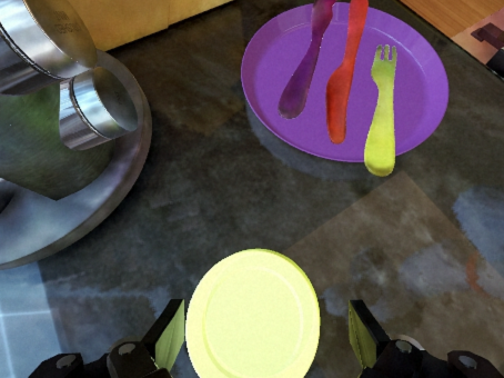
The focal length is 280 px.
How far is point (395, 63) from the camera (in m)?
0.277
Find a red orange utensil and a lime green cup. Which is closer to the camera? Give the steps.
Red orange utensil: pixel (334, 91), depth ~ 25.9 cm
Lime green cup: pixel (240, 294), depth ~ 12.1 cm
Depths: 12.1 < 25.9
Closer to the camera: lime green cup
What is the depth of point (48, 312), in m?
0.190
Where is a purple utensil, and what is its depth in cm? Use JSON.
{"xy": [294, 92], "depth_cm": 26.0}
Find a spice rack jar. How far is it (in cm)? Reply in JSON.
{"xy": [0, 37], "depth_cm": 11.1}
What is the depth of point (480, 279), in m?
0.201
